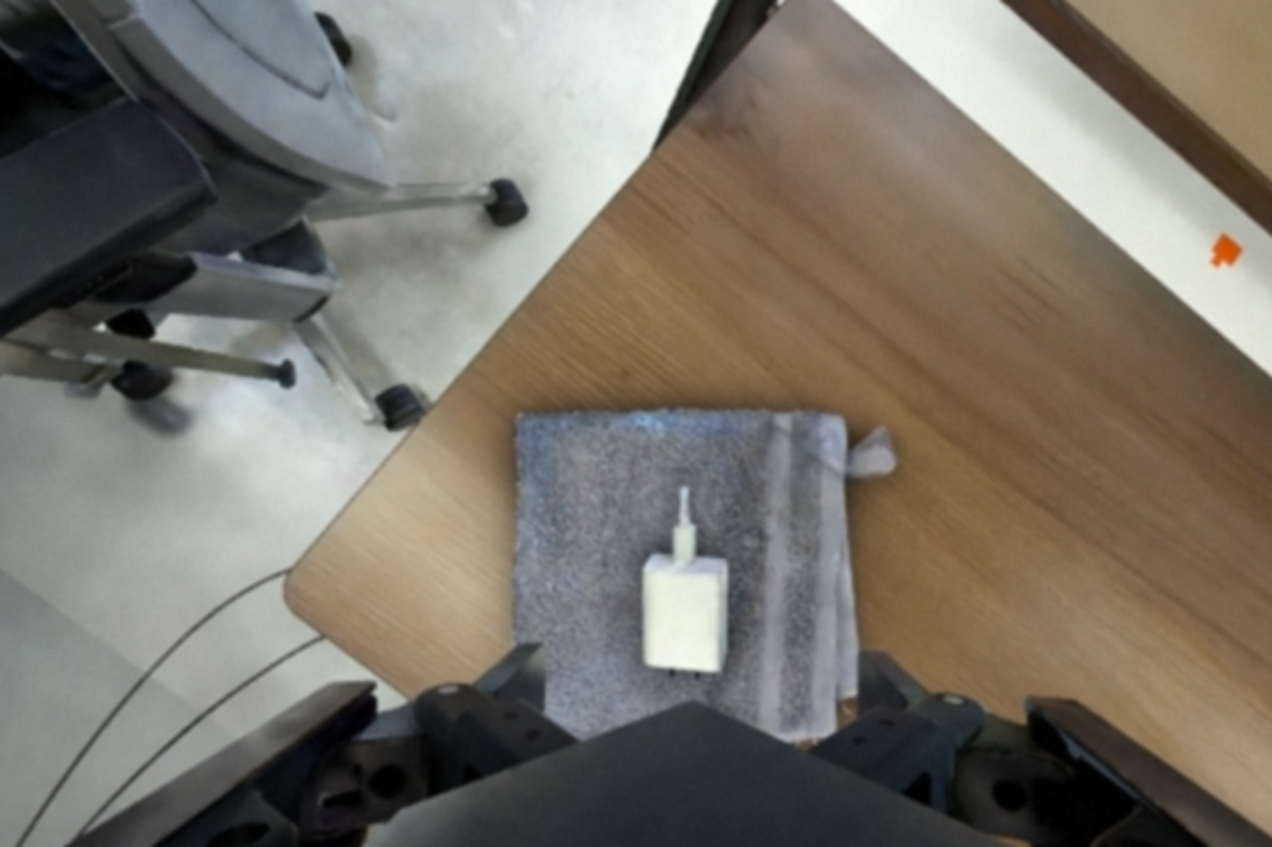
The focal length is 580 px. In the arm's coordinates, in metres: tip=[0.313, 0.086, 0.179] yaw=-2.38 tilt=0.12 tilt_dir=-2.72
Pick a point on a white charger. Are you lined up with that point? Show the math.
White charger: at (678, 607)
Going straight down, the gripper lands at: (681, 595)
Gap right in the image: about -0.002 m
Gap up in the image: about -0.005 m
Image right, in the arm's axes = (cos(yaw), sin(yaw)) = (cos(-2.38), sin(-2.38)) = (-0.724, -0.690)
Image up, in the arm's axes = (-sin(yaw), cos(yaw)) = (0.690, -0.724)
Move = gap right * image right + gap up * image up = -0.002 * (-0.724, -0.690) + (-0.005) * (0.690, -0.724) = (-0.002, 0.005) m
Goal = tip + move = (0.313, 0.086) + (-0.002, 0.005) = (0.311, 0.091) m
Distance to move = sqrt((-0.002)^2 + 0.005^2) = 0.005 m
Lined up (within 0.02 m)? 0.005 < 0.02, so yes
